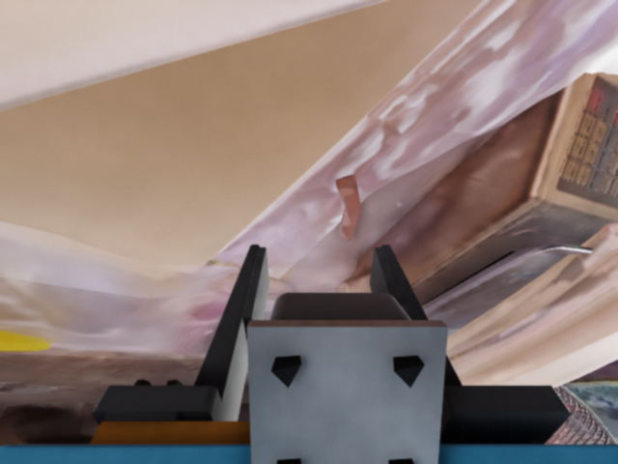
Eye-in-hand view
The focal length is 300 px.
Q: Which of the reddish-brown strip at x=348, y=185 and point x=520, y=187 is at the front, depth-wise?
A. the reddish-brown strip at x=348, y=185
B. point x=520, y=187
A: B. point x=520, y=187
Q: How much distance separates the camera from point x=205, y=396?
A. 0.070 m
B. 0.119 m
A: A. 0.070 m
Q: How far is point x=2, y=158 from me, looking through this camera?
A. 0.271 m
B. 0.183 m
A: B. 0.183 m
